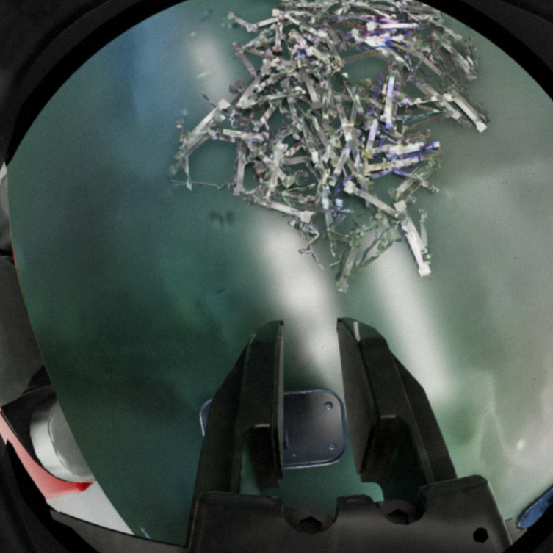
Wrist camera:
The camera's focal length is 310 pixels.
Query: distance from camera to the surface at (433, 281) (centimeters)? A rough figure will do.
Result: Roughly 14 centimeters.
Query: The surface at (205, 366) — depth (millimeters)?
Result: Roughly 143 millimeters.
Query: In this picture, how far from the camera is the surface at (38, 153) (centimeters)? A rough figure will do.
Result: Roughly 16 centimeters.
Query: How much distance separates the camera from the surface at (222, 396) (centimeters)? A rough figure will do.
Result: Roughly 7 centimeters.
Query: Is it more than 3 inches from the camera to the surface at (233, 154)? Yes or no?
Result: Yes.
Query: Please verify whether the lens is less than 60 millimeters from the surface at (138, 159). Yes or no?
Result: No.
